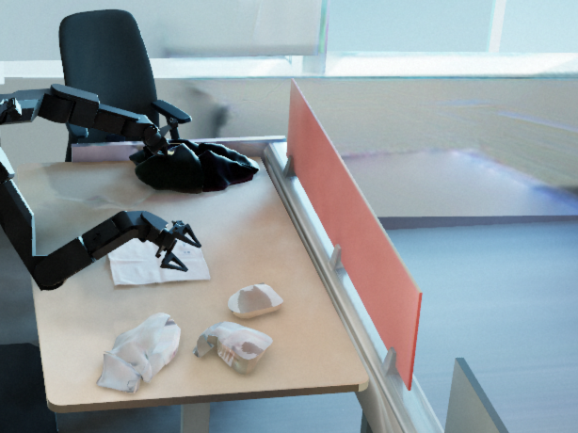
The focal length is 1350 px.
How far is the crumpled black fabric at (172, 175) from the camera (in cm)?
477.3
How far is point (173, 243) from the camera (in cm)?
397.2
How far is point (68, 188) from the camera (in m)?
4.766
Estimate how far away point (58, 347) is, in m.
3.875
